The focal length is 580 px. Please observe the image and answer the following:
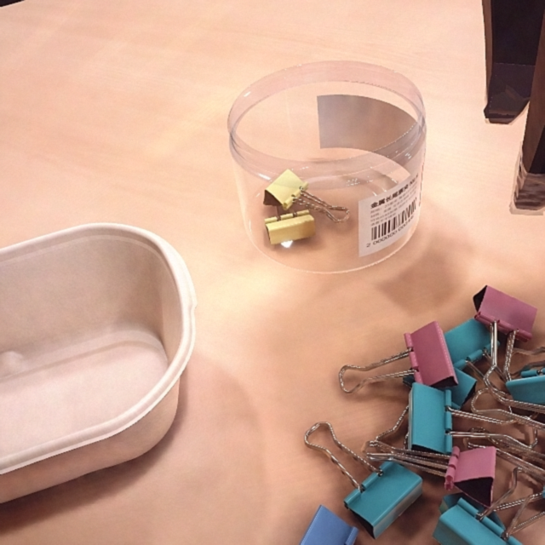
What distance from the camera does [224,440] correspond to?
0.24 metres

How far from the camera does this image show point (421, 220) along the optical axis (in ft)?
1.05

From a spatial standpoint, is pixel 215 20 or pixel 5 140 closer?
pixel 5 140

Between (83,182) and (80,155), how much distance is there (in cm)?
3.5

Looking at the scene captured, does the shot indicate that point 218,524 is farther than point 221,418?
No

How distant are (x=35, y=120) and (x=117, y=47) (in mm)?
126

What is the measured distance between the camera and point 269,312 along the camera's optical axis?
28.7 centimetres

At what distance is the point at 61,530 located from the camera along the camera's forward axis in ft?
0.73

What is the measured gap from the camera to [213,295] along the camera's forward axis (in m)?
0.30

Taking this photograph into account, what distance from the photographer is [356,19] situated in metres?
0.52

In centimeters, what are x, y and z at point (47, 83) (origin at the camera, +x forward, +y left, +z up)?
(49.6, 19.3, 16.2)

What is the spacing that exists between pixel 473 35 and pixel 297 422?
0.37 meters

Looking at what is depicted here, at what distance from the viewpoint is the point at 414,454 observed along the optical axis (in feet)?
0.73

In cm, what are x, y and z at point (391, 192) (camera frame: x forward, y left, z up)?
(27.0, -5.5, 3.7)

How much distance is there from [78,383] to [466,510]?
17.2 cm

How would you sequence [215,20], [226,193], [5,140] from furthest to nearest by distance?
[215,20] → [5,140] → [226,193]

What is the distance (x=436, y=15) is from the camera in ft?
1.64

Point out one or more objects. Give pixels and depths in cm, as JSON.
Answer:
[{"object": "clear container", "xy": [358, 149], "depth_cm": 35.4}]
